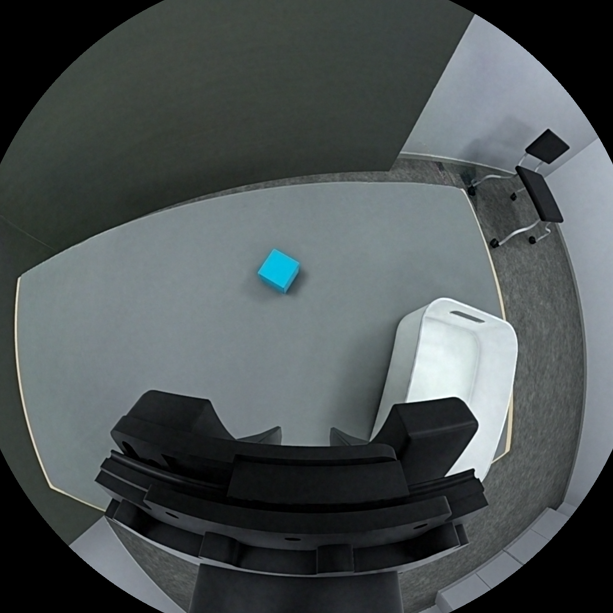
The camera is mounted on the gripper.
Query: At what distance from the camera does the blue cube at pixel <277, 264> appear? Use a full sentence.
Result: The distance from the camera to the blue cube at pixel <277, 264> is 29.8 centimeters.
Query: Okay, the point at <241, 395> versus the point at <398, 147>: which one's closer to the camera? Use a full sentence.
Result: Checking the point at <241, 395> against the point at <398, 147>, the one with less depth is the point at <241, 395>.
Query: depth of the office chair at pixel <542, 206>
Use a full sentence.
Result: Relative to the camera, the office chair at pixel <542, 206> sits at a depth of 83.6 centimeters.
Query: What distance is the point at <426, 354> from the camera at? Use a full sentence.
Result: The range from the camera to the point at <426, 354> is 33.3 centimeters.
Query: What's the camera's distance to the point at <358, 216>? Use a full sentence.
Result: The distance between the lens and the point at <358, 216> is 36.3 centimeters.
Query: Roughly how far is the office chair at pixel <542, 206> from the blue cube at pixel <277, 264> in the actual scene? Use a full sentence.
Result: Between the office chair at pixel <542, 206> and the blue cube at pixel <277, 264>, the distance is 174.1 centimeters.
